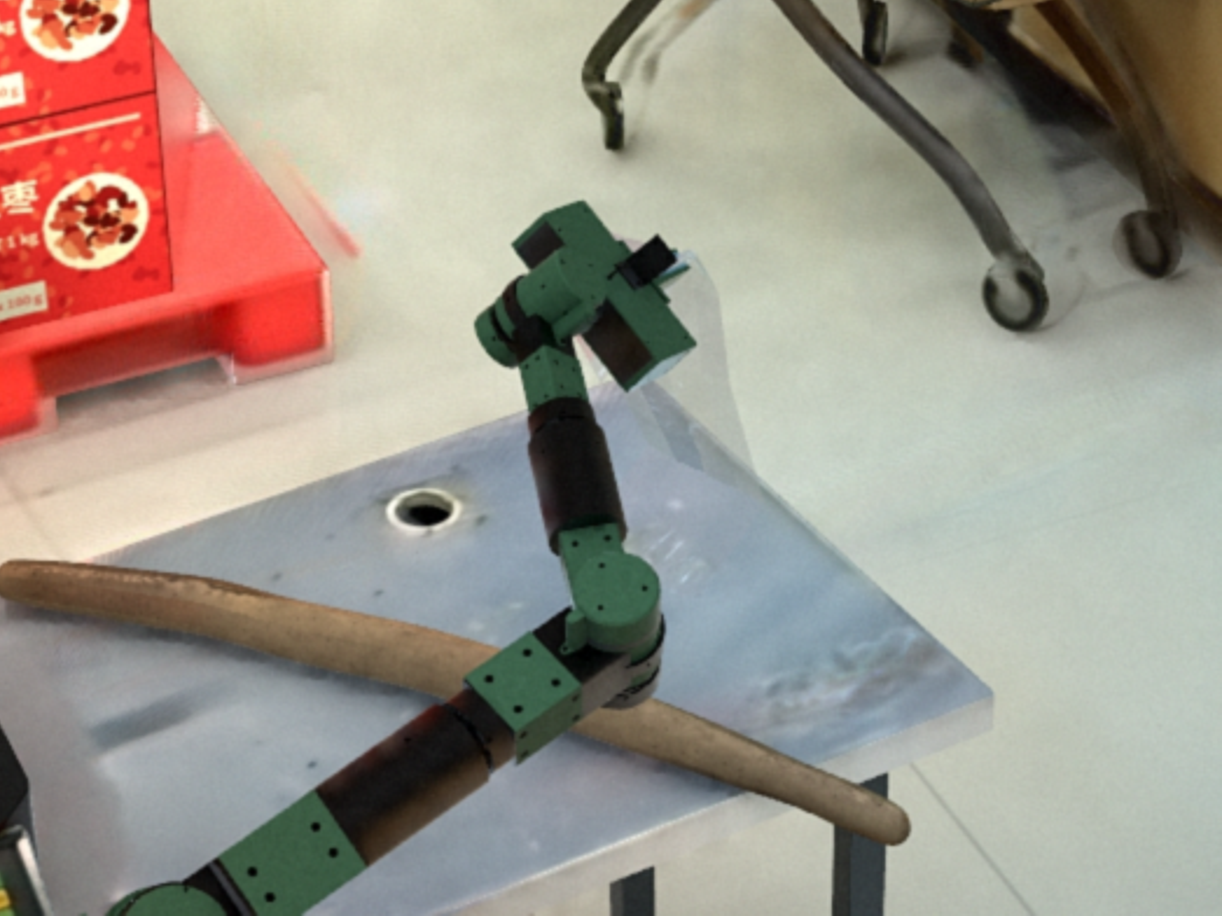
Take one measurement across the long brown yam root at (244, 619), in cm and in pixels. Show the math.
Real size: about 5.1 cm
Endpoints: (239, 644), (252, 588)
Size in pixels = sqrt((252 - 239)^2 + (644 - 588)^2) = 57 px
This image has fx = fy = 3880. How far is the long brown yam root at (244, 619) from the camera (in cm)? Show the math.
Depth = focal length * real size / size in pixels = 3880 * 5.1 / 57 = 347.2 cm
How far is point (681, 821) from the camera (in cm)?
326.0
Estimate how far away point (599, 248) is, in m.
3.150
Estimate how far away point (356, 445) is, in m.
5.120
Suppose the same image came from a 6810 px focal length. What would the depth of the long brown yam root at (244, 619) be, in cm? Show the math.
Depth = focal length * real size / size in pixels = 6810 * 5.1 / 57 = 609.3 cm
